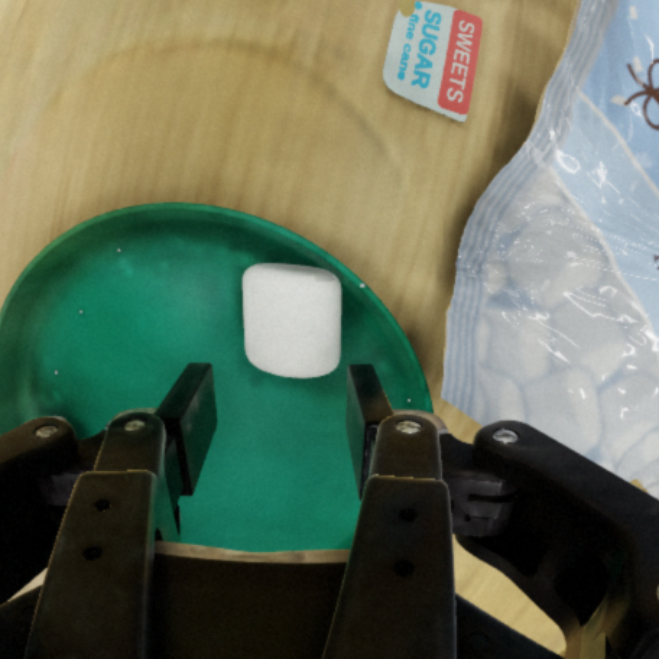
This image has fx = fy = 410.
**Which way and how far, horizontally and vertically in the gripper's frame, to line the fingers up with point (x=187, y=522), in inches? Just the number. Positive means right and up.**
-1.9, -3.2

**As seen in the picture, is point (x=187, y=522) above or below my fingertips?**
below

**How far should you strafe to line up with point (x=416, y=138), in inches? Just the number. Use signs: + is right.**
+1.8

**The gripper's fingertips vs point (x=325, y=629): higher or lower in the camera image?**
higher

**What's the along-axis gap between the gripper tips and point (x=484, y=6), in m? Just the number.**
0.030

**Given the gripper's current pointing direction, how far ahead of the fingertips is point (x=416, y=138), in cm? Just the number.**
3.0

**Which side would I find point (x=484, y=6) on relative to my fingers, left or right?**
right

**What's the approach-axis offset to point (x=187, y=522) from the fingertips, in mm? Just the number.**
27

